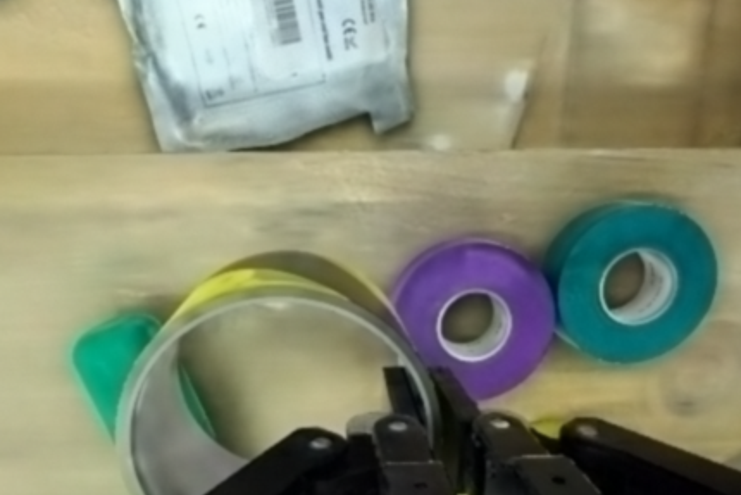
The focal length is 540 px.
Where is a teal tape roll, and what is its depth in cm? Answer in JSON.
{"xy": [683, 300], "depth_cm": 24.1}
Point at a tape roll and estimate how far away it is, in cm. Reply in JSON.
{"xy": [149, 409], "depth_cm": 15.6}
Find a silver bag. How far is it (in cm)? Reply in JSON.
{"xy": [290, 56], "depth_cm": 35.2}
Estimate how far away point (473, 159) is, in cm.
24.1
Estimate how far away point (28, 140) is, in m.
0.370
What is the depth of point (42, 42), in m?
0.356
